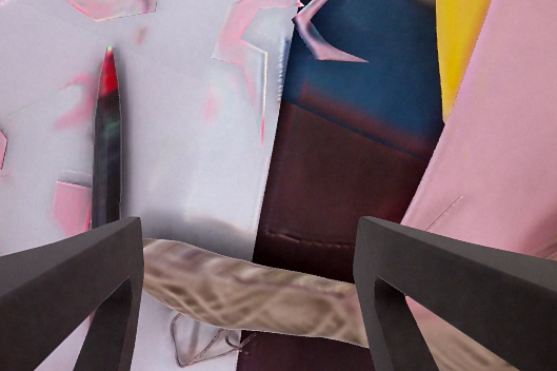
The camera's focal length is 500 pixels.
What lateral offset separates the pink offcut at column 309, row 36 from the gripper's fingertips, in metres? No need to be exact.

right 0.03 metres

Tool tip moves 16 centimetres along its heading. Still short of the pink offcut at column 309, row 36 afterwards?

no

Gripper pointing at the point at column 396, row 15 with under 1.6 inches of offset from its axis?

no

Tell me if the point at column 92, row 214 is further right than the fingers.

no

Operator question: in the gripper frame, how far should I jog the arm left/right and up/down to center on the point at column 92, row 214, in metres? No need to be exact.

left 0.06 metres, then down 0.04 metres

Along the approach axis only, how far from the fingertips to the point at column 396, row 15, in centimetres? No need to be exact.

14 centimetres

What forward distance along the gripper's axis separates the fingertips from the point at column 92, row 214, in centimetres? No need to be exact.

9 centimetres

